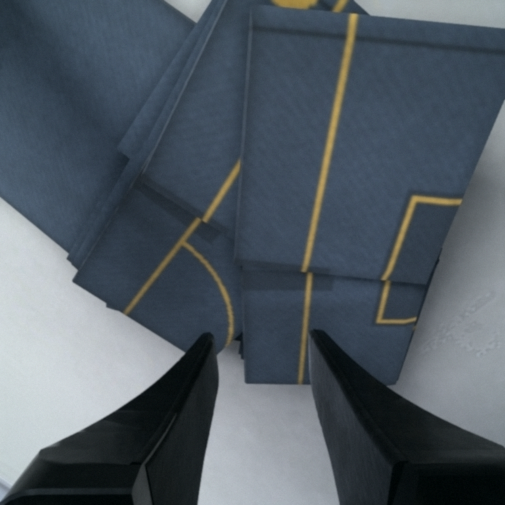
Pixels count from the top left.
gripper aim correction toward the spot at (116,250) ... 6.6 centimetres to the left, then 3.4 centimetres up
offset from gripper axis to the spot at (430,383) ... 10.4 centimetres to the right, then 5.8 centimetres down
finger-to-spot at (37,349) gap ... 18.5 centimetres
